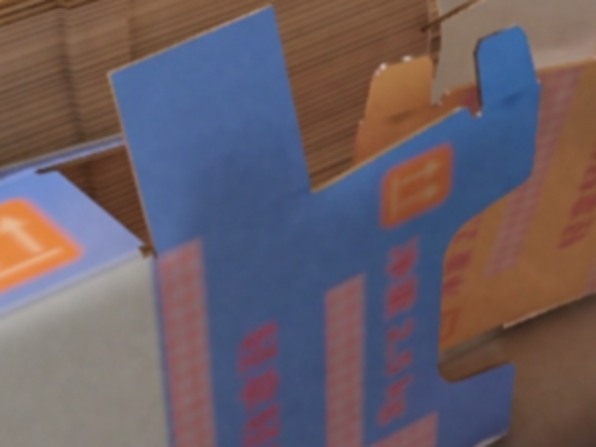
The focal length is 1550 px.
Depth to the cardboard packaging at pixel column 115, row 387, please. Report lengths in inches.

26.7 inches.

Depth to the point at column 236, row 385, please. Report lengths in inches.

28.6 inches.

Depth to the point at column 61, row 254, please. Report lengths in inches.

25.5 inches.

Depth to the point at column 5, row 168, please. Report lengths in inches.

30.0 inches.

Depth to the point at column 594, row 272, please. Report lengths in inches.

38.3 inches.

